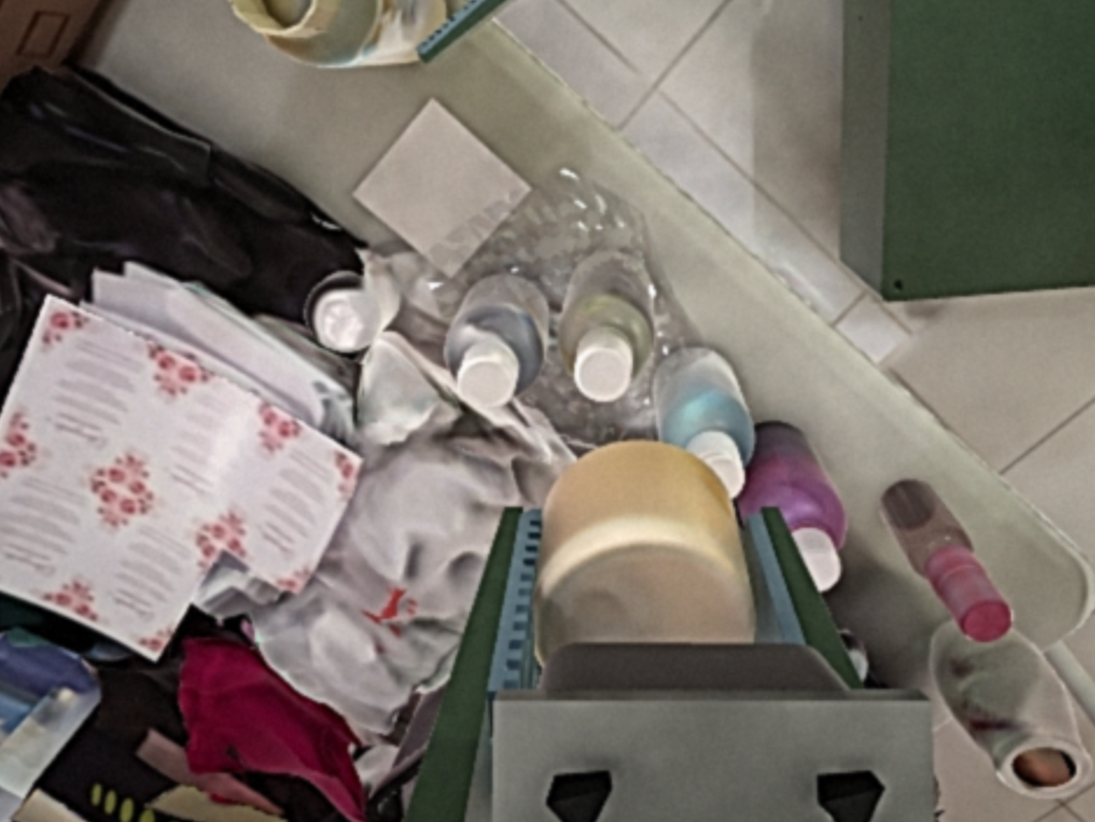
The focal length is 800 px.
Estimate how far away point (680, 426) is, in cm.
45.4
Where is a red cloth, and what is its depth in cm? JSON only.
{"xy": [257, 694], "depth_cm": 57.3}
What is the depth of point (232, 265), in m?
0.475
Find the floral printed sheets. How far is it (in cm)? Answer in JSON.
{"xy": [241, 447], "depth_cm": 48.3}
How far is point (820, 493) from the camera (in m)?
0.472
